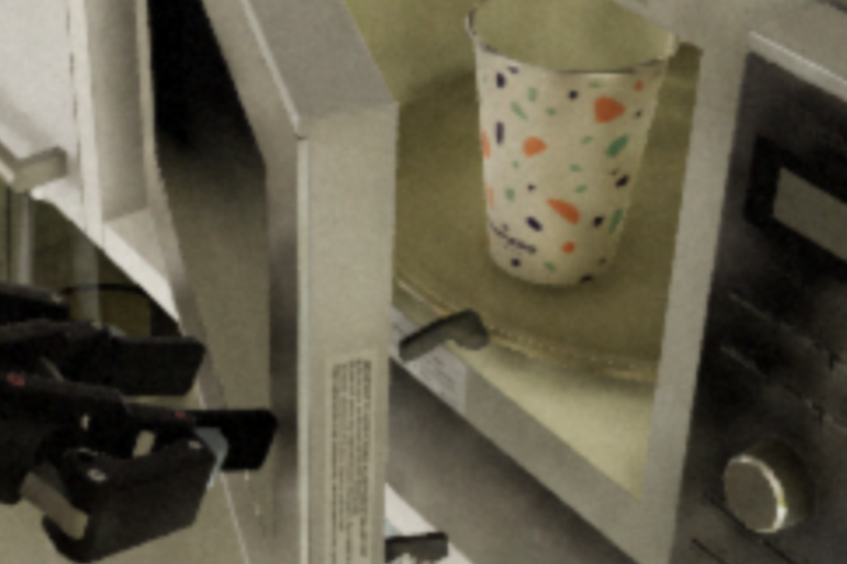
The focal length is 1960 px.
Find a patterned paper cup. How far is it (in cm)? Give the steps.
Position in the image: (547, 103)
Edges: (479, 108), (640, 158)
Apparent span = √((640 - 479)² + (158 - 108)²) = 169 px
Actual span ≈ 7.1 cm
Depth = focal length × actual span / apparent span = 1960 × 7.1 / 169 = 82.3 cm
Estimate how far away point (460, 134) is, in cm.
98.2
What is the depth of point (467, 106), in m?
1.004
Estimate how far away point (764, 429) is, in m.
0.635
